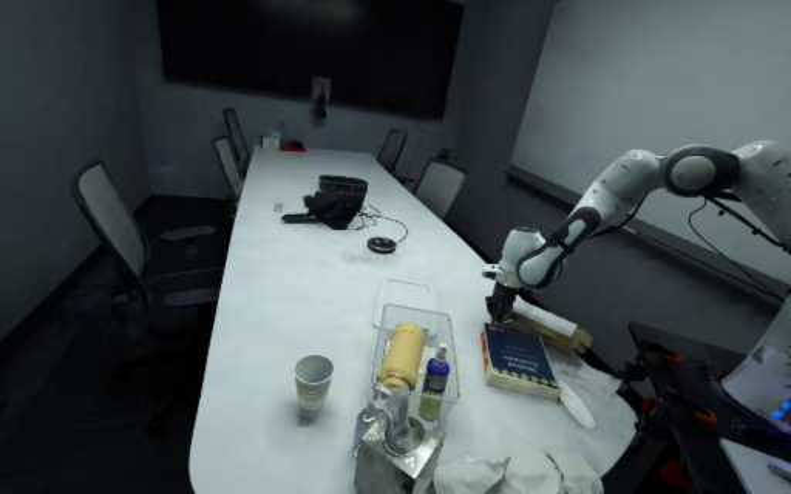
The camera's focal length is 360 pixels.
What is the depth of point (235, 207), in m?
2.035
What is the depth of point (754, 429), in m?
0.723
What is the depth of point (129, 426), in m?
1.450
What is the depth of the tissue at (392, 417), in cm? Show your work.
Real span ≈ 9.2 cm
Endpoints: (391, 393), (394, 450)
Span in pixels = √((394 − 391)² + (450 − 393)²) = 57 px
Distance from the camera = focal length × real span ÷ span in pixels = 360 × 9.2 ÷ 57 = 58.1 cm
